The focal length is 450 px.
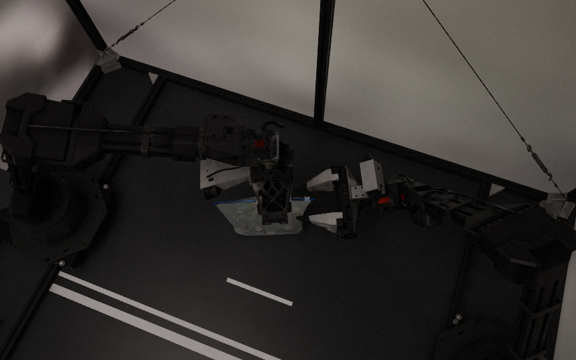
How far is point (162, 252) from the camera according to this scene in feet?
3.27

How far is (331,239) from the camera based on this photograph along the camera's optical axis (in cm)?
100.1

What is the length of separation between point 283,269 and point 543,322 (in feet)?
1.65

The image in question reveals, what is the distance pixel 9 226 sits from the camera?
97.3 cm

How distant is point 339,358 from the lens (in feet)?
2.98

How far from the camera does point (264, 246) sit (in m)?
1.00

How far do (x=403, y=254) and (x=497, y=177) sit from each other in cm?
28.1

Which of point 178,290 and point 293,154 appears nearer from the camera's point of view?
point 178,290

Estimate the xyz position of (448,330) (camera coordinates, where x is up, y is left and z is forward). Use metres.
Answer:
(-0.301, -0.319, 0.903)

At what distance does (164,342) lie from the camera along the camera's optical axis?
0.93 m

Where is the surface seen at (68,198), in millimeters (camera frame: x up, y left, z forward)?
(-38, 445, 916)

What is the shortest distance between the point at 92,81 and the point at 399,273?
88.0 cm

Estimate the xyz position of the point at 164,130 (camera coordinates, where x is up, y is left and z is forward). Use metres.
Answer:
(0.072, 0.181, 0.659)

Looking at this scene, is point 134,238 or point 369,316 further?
point 134,238

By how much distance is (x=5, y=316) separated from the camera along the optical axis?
3.129ft

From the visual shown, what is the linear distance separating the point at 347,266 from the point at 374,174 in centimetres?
27.6

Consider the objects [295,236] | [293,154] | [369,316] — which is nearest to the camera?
[369,316]

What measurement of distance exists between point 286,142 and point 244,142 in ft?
1.45

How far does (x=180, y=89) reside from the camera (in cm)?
115.9

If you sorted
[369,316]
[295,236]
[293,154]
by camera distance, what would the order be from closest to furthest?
[369,316] < [295,236] < [293,154]

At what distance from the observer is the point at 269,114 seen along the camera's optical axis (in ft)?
3.68

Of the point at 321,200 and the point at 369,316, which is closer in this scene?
the point at 369,316

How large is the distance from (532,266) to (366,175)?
1.032ft
